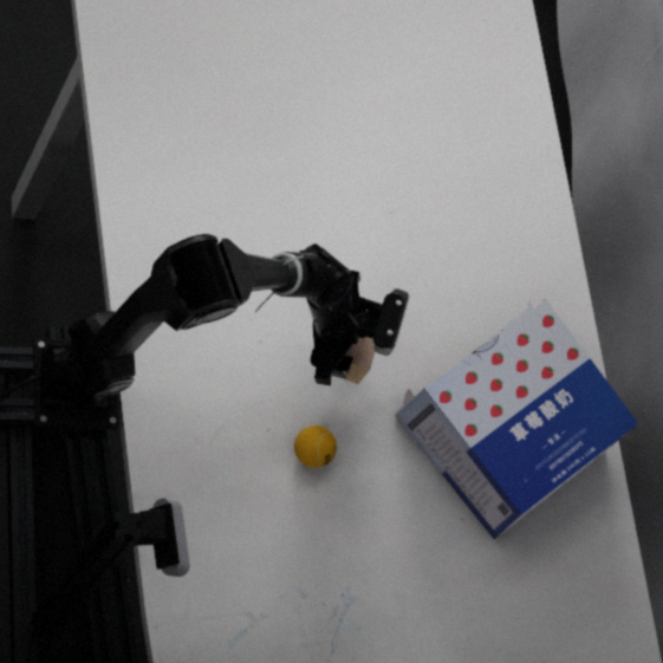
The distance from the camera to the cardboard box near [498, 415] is 3.52 m.
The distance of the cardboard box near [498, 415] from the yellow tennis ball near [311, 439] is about 0.25 m.
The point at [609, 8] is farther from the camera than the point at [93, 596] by 0.89 m.
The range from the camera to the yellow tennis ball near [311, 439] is 3.51 m.
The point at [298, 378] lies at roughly 3.60 m from the camera.
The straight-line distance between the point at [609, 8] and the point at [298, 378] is 1.07 m.
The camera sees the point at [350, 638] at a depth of 3.50 m.
